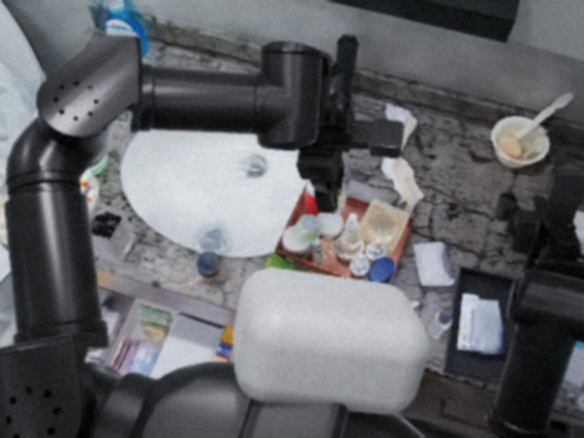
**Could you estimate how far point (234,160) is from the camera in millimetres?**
1490 mm

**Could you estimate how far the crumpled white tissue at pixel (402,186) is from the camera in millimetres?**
1274 mm

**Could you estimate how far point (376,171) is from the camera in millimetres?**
1299 mm

